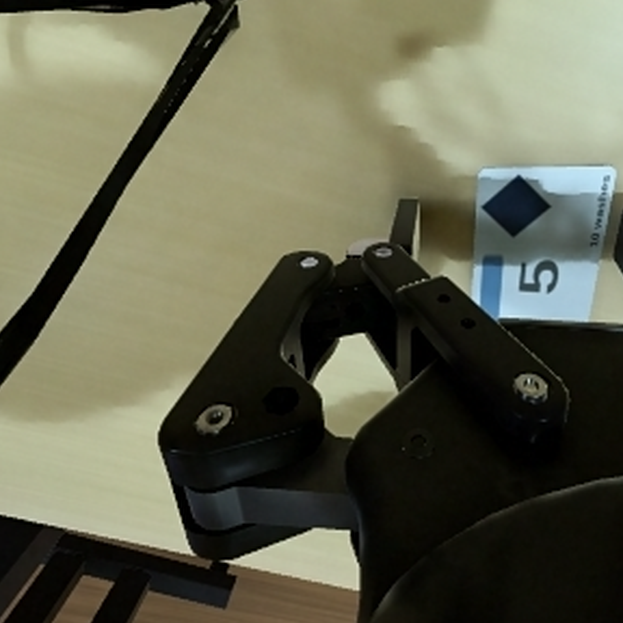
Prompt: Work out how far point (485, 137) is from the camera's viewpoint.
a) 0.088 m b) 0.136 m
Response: b) 0.136 m

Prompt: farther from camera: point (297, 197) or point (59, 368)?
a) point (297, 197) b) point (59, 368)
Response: b) point (59, 368)

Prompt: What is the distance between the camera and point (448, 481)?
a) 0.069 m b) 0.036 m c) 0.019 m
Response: a) 0.069 m

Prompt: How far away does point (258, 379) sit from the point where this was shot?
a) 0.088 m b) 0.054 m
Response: a) 0.088 m

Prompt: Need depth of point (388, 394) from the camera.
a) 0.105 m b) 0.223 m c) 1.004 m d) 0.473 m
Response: b) 0.223 m

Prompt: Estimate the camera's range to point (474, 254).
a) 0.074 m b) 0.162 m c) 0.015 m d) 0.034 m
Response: b) 0.162 m

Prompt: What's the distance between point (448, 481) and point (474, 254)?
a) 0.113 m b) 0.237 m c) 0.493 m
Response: a) 0.113 m

